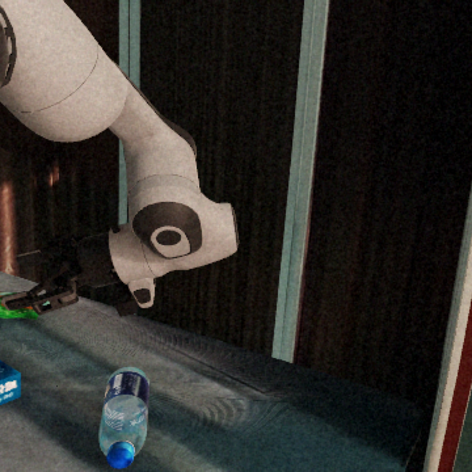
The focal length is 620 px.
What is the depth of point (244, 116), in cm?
143.8
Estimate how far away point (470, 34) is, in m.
1.26
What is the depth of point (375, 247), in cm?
139.2
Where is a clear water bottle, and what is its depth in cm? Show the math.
Position in the image: (121, 409)
Opposite edges: (102, 409), (148, 413)
Apparent span = √((148 − 102)² + (413 − 409)²) = 46 px
True span ≈ 6.7 cm
Depth = focal length × true span ÷ apparent span = 620 × 6.7 ÷ 46 = 90.3 cm
